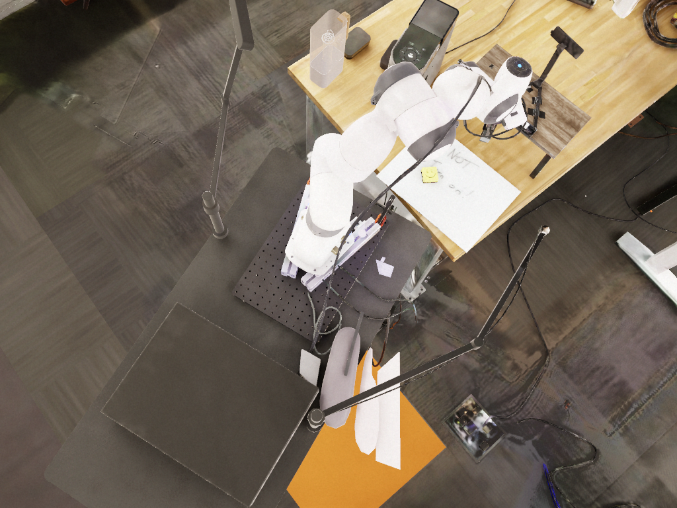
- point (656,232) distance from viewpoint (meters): 2.93
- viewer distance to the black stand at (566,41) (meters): 1.87
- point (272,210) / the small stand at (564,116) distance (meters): 0.99
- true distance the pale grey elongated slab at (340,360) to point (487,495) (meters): 1.16
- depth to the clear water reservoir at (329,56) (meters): 2.06
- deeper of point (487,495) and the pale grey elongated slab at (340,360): point (487,495)
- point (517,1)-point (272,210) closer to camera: point (272,210)
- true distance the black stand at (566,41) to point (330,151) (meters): 0.90
